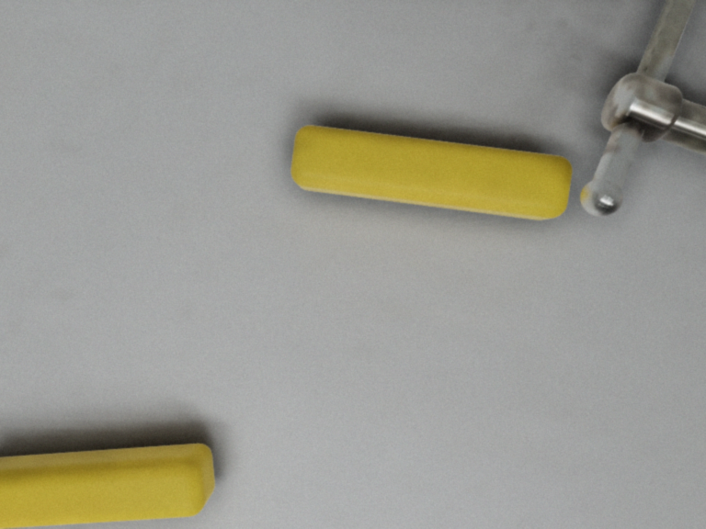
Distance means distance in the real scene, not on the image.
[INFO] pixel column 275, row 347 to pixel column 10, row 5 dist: 93 mm
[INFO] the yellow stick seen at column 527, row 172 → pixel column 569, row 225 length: 20 mm
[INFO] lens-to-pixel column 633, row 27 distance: 105 mm
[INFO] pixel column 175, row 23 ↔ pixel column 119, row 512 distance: 100 mm
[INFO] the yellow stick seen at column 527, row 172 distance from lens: 94 mm
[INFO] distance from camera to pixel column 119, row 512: 98 mm
